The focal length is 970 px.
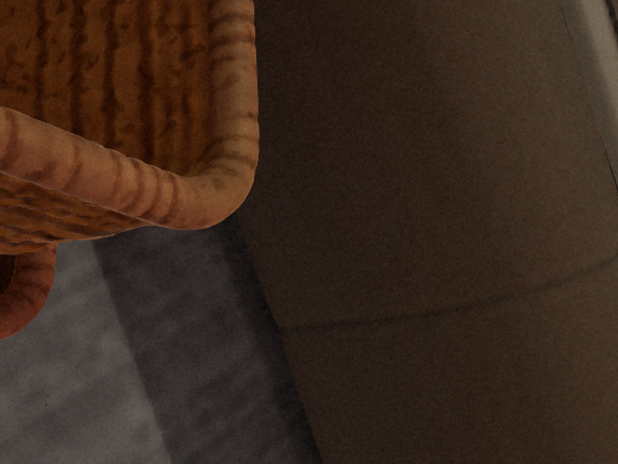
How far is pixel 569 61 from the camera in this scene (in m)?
0.437

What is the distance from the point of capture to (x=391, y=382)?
48.7cm

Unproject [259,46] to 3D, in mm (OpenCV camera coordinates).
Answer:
(-25, -94, 492)

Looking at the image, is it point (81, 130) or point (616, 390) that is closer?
point (81, 130)

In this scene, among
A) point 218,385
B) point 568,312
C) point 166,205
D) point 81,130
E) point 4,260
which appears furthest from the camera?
point 218,385

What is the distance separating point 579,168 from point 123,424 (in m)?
0.267

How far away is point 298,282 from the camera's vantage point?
1.751ft

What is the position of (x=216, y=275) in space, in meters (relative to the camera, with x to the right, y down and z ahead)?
(-0.056, 0.026, 0.591)

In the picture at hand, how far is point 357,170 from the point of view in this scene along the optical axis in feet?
1.503

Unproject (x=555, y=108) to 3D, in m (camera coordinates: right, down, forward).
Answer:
(0.106, -0.053, 0.418)

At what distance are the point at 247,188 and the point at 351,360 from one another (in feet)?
0.855

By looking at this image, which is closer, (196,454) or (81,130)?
(81,130)

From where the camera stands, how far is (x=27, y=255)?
0.348 m

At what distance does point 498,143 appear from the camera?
1.355 ft

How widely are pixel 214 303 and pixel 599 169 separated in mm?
250

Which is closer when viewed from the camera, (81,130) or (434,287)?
(81,130)

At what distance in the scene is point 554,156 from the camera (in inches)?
16.34

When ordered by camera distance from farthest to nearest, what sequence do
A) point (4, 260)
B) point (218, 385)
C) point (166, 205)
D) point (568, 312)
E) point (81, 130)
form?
point (218, 385) → point (568, 312) → point (4, 260) → point (81, 130) → point (166, 205)

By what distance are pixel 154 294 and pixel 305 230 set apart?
0.101 metres

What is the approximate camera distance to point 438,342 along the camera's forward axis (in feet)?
1.479

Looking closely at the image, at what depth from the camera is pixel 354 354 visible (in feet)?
1.672

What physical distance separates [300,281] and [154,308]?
8.5 centimetres

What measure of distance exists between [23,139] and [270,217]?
0.327 m
